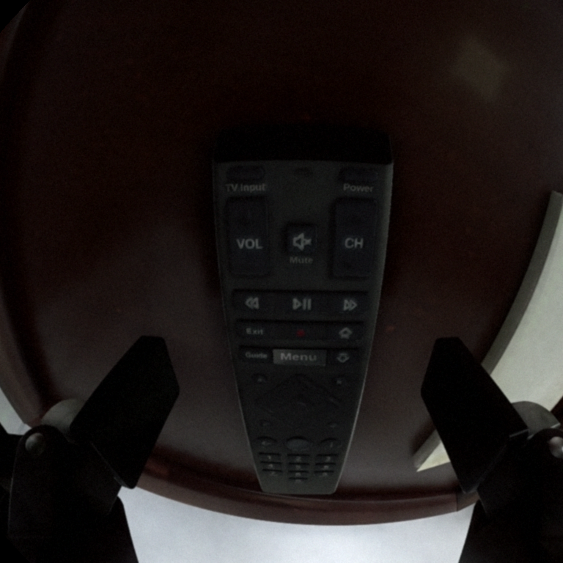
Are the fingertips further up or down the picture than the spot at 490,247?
down
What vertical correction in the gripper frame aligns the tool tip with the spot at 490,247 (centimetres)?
3.0 up
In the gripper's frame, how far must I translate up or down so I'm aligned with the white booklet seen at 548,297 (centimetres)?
1.1 up
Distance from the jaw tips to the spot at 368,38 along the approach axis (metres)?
0.007
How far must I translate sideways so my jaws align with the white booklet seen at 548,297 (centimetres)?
10.8 to the right
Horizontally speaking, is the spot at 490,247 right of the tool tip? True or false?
true
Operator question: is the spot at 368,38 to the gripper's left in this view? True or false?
false
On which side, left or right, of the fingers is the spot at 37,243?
left
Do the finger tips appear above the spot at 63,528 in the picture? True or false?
true
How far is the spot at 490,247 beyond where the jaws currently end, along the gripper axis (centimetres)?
1.5
